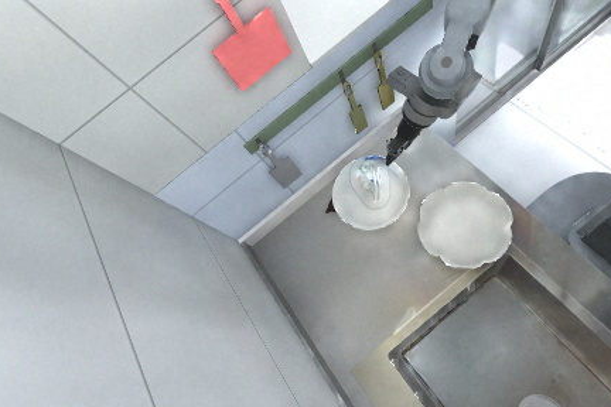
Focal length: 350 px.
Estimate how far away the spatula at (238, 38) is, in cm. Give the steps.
Real span ~ 11.0 cm
Edge pixels: (215, 57), (272, 12)
Apparent span = sqrt((272 - 215)**2 + (57 - 12)**2) = 73 px
Depth = focal length * real span / apparent span = 350 * 11.0 / 73 = 52.7 cm
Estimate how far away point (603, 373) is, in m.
0.797
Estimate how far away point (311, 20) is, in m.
0.707
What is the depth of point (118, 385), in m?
0.301
